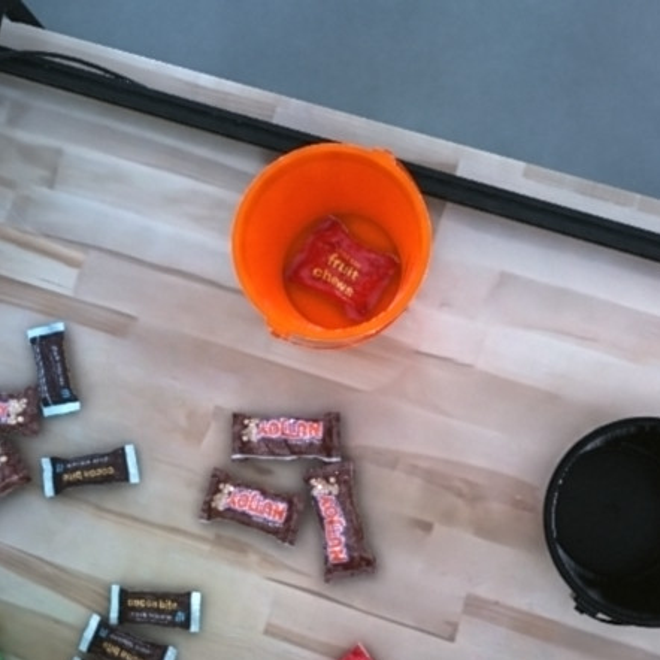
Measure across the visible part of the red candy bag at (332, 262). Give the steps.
Physical size ≈ 7.9 cm
Edge pixels: (304, 245), (382, 292)
Apparent size = √((382 − 304)² + (292 − 245)²) = 91 px
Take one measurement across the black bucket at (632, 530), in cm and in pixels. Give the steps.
Physical size ≈ 14.8 cm
Edge pixels: (650, 416), (650, 628)
Apparent size = 628 − 416 = 212 px
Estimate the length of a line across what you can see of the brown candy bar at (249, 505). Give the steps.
Physical size ≈ 8.4 cm
Edge pixels: (206, 493), (299, 520)
Apparent size = √((299 − 206)² + (520 − 493)²) = 97 px
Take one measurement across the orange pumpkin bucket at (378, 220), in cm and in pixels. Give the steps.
Physical size ≈ 15.0 cm
Edge pixels: (231, 246), (431, 246)
Apparent size = 431 − 231 = 200 px
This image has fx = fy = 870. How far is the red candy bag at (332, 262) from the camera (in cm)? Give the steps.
Depth = focal length × physical size / apparent size = 870 × 7.9 / 91 = 75.5 cm
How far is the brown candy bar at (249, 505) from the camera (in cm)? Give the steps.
Depth = focal length × physical size / apparent size = 870 × 8.4 / 97 = 75.3 cm
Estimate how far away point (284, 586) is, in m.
0.75
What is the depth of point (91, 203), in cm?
80.0
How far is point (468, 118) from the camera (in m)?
1.68
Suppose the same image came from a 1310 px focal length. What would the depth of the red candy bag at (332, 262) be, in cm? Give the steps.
Depth = focal length × physical size / apparent size = 1310 × 7.9 / 91 = 113.7 cm
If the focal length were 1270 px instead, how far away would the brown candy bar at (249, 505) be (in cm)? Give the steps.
Depth = focal length × physical size / apparent size = 1270 × 8.4 / 97 = 110.0 cm
